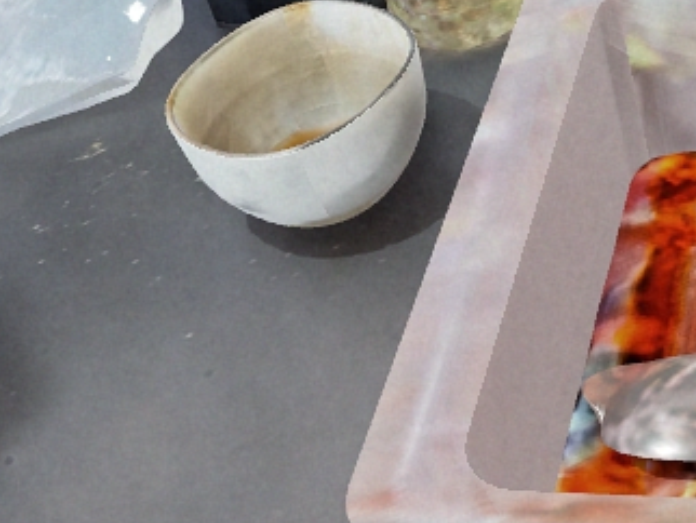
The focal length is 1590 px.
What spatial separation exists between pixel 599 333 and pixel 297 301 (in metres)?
0.164

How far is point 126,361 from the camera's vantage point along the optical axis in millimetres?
716

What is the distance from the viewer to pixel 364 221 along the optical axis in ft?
2.417

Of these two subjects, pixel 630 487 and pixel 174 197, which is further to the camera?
pixel 174 197

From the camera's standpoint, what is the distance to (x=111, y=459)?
67.2 centimetres

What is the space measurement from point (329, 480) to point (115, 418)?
0.377 ft

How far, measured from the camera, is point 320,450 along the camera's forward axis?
2.094 feet

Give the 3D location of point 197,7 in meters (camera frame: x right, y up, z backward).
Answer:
(-0.089, 0.150, -0.933)

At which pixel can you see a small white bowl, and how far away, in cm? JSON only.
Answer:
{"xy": [286, 113], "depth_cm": 78.4}

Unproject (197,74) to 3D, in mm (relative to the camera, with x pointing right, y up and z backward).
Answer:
(-71, 89, -752)

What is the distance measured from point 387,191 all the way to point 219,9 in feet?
0.685

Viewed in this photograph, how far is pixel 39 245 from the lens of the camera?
0.803m

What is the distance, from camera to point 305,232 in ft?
2.442

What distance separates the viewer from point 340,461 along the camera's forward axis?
0.631m

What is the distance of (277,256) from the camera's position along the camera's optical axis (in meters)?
0.738

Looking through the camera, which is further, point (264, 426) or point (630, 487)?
point (264, 426)

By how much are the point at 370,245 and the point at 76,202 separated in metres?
0.182
